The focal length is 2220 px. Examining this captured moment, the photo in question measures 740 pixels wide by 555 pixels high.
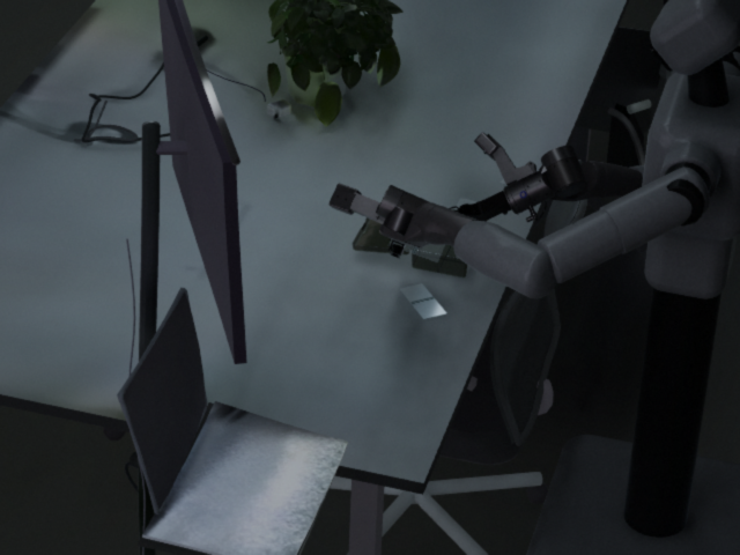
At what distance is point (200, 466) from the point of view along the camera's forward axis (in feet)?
12.006

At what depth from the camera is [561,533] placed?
14.706ft

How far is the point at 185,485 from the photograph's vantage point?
3617mm

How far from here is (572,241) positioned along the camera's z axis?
378.0 cm

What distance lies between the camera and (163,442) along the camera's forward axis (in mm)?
3560

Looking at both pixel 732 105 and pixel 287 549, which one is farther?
pixel 732 105

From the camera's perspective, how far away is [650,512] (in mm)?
4453

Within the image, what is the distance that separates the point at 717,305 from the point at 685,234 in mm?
227

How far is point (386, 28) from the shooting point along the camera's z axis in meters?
4.820

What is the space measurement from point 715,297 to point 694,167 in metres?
0.413

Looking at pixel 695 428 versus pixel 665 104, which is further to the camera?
pixel 695 428

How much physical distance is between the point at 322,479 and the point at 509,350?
0.801m

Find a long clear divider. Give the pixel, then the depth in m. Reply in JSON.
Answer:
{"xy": [423, 304], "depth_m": 4.270}

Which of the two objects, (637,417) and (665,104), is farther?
(637,417)

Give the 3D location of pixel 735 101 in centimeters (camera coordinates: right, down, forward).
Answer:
(65.7, -31.7, 398.2)

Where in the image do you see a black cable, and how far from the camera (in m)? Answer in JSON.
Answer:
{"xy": [87, 139], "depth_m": 4.729}

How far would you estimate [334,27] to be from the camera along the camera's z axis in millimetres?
4726

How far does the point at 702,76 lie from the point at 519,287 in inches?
20.63

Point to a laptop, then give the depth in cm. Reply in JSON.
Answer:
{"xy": [226, 475], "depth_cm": 364.6}

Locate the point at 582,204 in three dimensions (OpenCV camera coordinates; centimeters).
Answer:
(41.3, -14.3, 431.9)

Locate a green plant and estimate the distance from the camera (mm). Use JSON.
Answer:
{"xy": [315, 58], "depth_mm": 4743}
